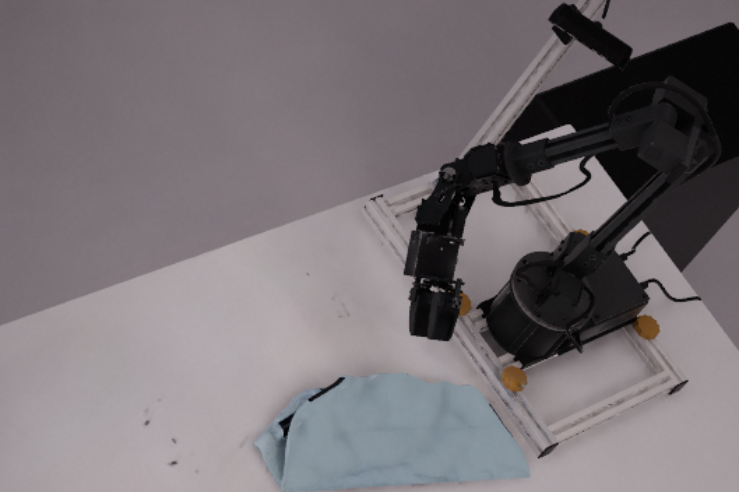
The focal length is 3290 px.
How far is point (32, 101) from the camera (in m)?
4.497
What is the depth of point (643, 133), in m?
3.332
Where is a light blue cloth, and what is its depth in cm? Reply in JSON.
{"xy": [396, 414], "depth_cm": 344.6}
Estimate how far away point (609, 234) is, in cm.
346.8
